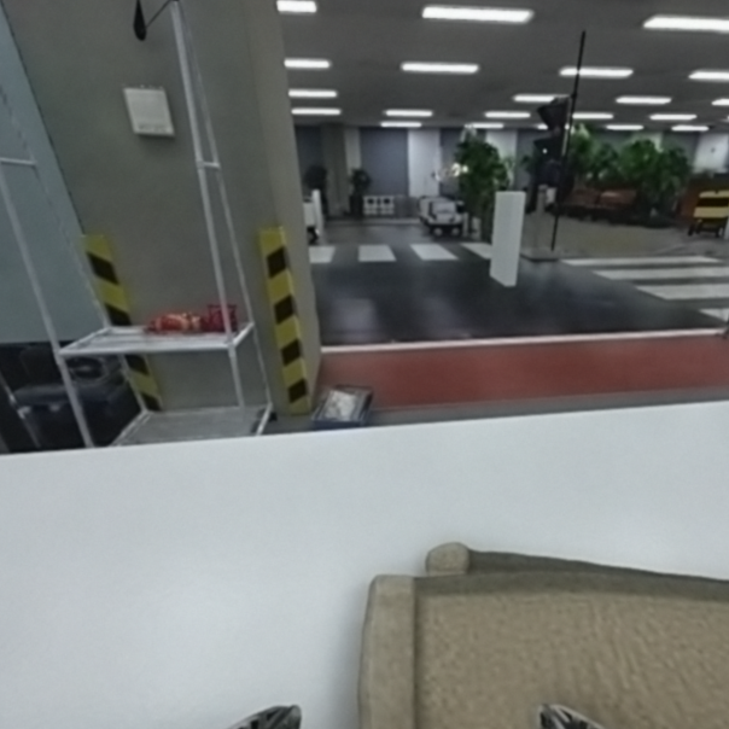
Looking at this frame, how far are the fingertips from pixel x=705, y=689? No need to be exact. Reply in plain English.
9 cm away.
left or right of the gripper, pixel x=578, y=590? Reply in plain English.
Right, judging by the image.
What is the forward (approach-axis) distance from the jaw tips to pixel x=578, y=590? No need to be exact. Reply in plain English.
6 cm.
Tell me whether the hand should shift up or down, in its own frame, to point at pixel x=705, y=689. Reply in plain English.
The gripper should go down.
